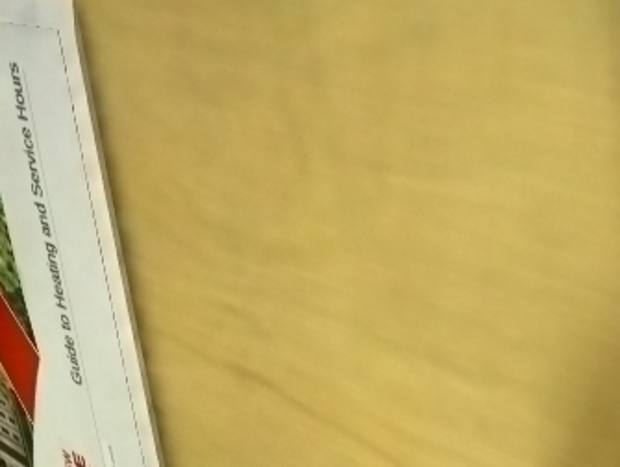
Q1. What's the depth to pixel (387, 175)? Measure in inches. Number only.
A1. 13.8

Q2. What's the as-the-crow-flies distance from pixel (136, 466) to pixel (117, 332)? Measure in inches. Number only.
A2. 2.2

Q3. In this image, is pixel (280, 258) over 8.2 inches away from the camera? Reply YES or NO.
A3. YES.

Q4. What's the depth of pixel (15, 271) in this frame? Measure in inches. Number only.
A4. 20.7

